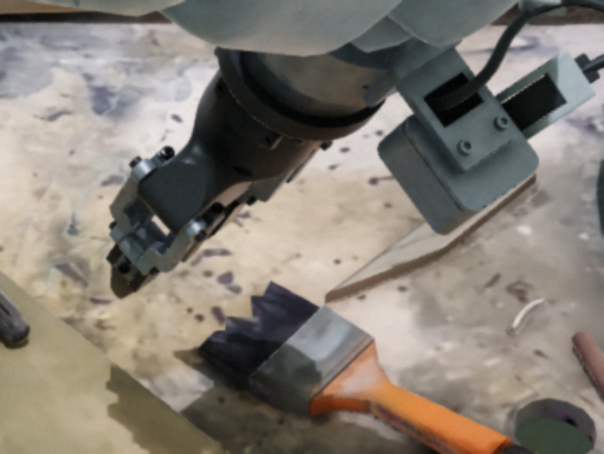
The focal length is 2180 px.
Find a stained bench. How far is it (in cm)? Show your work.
Pixel: (576, 416)
Edges: (517, 410), (595, 429)
Apparent size = √((595 - 517)² + (429 - 410)²) = 80 px
Real size ≈ 3.7 cm
Distance from the camera = focal length × real size / apparent size = 2180 × 3.7 / 80 = 100.8 cm
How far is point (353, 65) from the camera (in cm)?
76.3
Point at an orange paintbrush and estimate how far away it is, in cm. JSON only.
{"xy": [294, 334], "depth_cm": 104.7}
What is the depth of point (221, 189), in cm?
86.7
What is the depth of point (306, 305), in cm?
106.4
